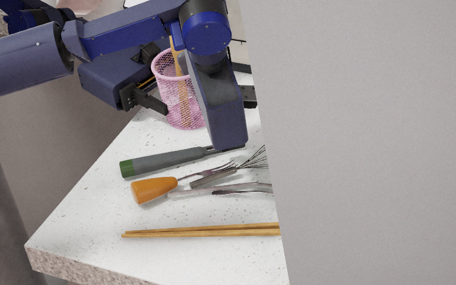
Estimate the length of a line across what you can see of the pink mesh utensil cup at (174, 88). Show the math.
Real span ≈ 11.8 cm
Opposite edges: (163, 51), (188, 129)
Apparent span = √((188 − 163)² + (129 − 51)²) = 82 px
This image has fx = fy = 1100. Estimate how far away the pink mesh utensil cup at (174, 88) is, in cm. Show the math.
Depth = focal length × real span / apparent span = 1100 × 11.8 / 82 = 158.3 cm
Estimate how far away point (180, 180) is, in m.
1.460
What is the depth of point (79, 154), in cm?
213.1
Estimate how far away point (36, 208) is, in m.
2.307
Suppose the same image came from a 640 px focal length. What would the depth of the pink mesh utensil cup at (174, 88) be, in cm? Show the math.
Depth = focal length × real span / apparent span = 640 × 11.8 / 82 = 92.1 cm
